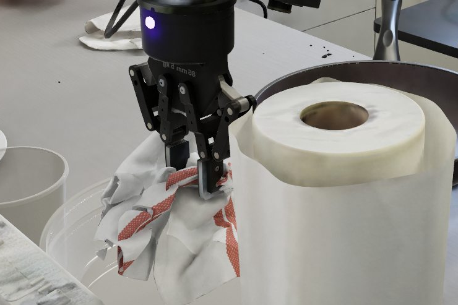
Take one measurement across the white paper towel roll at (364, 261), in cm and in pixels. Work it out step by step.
True size ≈ 13.2 cm
Edge pixels: (239, 261), (445, 261)
Size in pixels = 445 - 239 = 206 px
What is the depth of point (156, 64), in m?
0.761
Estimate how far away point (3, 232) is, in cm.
74.5
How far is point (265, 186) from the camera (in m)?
0.509
